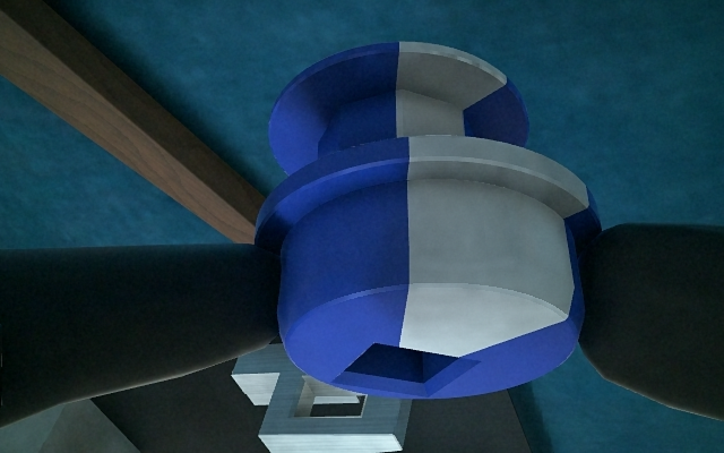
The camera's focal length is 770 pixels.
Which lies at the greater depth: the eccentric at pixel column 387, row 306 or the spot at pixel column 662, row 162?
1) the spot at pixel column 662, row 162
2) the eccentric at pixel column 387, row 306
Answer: 1) the spot at pixel column 662, row 162
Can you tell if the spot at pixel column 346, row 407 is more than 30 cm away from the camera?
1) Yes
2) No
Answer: 2) No
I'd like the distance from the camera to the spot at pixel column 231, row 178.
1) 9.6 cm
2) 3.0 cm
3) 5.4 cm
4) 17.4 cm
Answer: 4) 17.4 cm
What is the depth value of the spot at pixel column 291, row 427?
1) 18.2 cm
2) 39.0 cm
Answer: 1) 18.2 cm
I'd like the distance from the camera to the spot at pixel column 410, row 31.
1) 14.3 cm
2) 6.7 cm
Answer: 1) 14.3 cm
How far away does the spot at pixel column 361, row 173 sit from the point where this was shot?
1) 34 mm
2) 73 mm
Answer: 2) 73 mm
